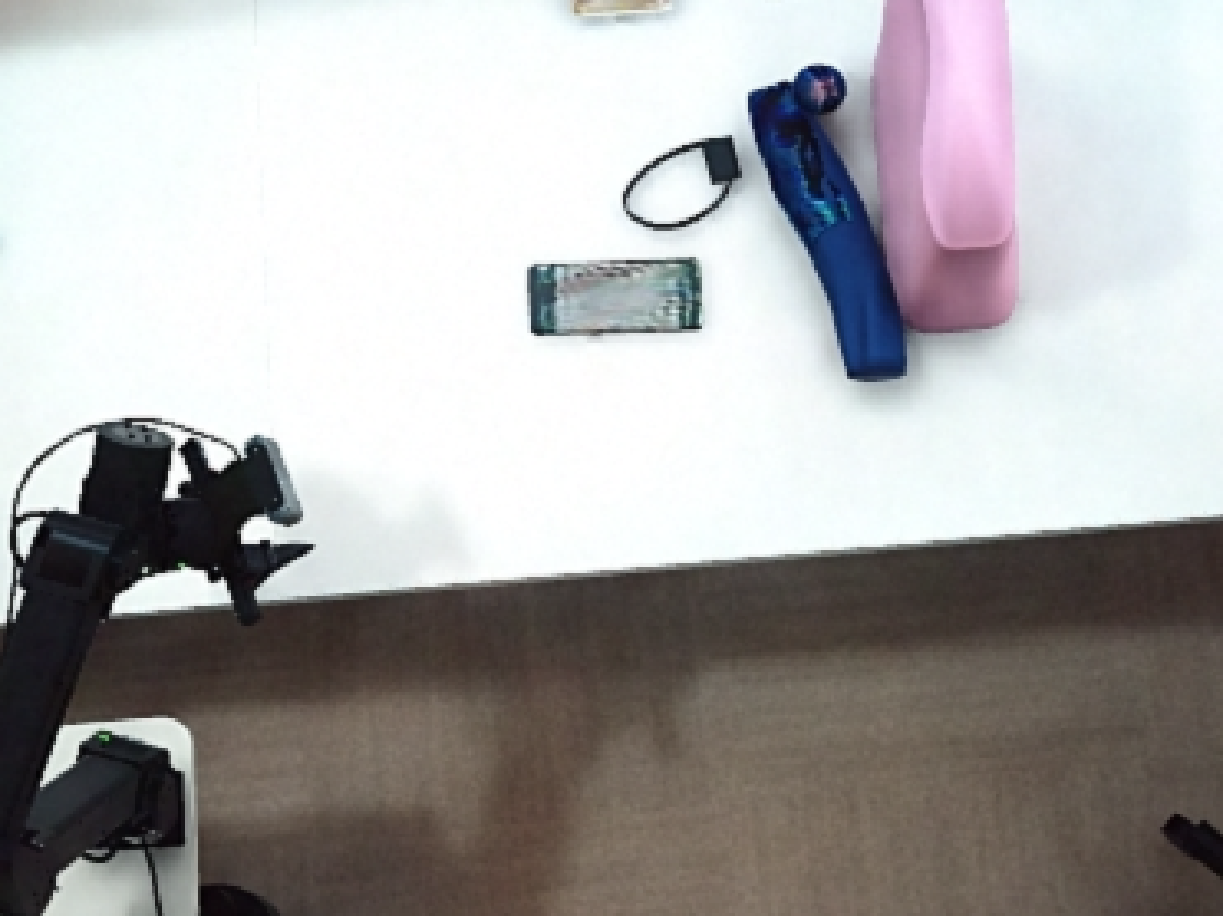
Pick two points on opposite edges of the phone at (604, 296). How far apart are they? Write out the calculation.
Real size ~ 16.5 cm
Edges: (528, 299), (701, 294)
Size in the image = sqrt((701 - 528)**2 + (299 - 294)**2) = 173 px
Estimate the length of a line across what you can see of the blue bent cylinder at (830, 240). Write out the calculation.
Real size ~ 28.9 cm
Edges: (793, 83), (865, 381)
Size in the image = sqrt((865 - 793)**2 + (381 - 83)**2) = 307 px
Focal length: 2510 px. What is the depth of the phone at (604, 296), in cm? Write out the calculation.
Depth = focal length * real size / size in the image = 2510 * 16.5 / 173 = 239.4 cm
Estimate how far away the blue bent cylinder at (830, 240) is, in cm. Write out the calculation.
Depth = focal length * real size / size in the image = 2510 * 28.9 / 307 = 236.3 cm
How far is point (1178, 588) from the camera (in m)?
3.01
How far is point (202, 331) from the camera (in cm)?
241.1
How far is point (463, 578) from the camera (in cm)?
232.2
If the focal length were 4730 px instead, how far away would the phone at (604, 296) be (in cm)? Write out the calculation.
Depth = focal length * real size / size in the image = 4730 * 16.5 / 173 = 451.1 cm
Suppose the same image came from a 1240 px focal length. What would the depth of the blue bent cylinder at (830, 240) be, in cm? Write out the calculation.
Depth = focal length * real size / size in the image = 1240 * 28.9 / 307 = 116.7 cm
